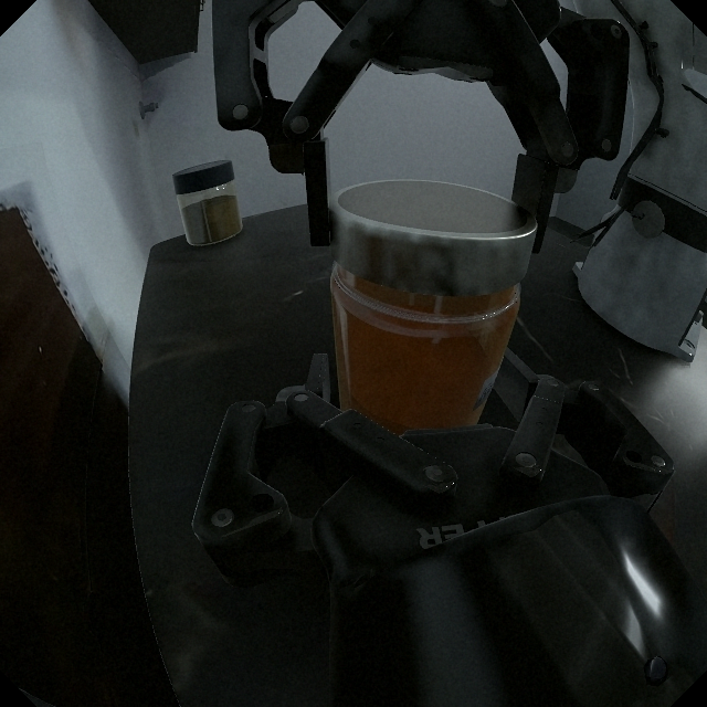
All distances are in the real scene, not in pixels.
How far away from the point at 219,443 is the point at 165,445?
116 mm

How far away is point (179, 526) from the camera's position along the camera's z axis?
0.14 meters

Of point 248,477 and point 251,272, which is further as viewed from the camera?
point 251,272

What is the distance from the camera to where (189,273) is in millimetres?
345

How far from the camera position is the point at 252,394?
204mm

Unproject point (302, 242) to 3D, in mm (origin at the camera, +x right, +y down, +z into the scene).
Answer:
(-64, -139, 390)

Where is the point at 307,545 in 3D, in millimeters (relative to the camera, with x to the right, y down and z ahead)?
(-11, 45, 68)

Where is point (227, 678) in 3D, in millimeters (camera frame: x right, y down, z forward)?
(-53, 137, 81)

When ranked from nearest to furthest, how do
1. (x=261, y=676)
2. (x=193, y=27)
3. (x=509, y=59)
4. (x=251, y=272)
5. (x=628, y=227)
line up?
(x=509, y=59), (x=261, y=676), (x=628, y=227), (x=251, y=272), (x=193, y=27)

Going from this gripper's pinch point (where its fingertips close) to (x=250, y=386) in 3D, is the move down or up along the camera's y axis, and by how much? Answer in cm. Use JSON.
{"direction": "down", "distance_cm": 1.9}

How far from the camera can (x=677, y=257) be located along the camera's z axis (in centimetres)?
17.5

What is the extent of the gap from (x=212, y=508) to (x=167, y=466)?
12.5cm

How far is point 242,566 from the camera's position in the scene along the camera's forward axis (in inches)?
2.59

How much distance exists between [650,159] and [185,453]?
1.373ft

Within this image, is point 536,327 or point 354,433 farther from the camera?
point 536,327

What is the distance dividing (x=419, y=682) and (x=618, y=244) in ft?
1.14

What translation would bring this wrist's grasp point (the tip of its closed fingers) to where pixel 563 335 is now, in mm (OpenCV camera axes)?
(152, -18, 71)

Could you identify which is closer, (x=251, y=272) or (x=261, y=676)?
(x=261, y=676)

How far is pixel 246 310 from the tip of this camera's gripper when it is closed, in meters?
0.17

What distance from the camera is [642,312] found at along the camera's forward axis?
21.8 cm

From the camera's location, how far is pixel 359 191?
0.386 ft

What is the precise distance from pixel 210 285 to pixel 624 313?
0.42 m

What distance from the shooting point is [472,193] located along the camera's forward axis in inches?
4.68

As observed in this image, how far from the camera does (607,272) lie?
0.25 meters

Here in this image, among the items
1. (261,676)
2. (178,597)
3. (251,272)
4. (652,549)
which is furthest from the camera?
(251,272)

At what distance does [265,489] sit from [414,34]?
0.13 metres

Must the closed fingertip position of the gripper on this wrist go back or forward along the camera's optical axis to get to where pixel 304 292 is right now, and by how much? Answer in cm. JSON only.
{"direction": "forward", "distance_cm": 12.5}
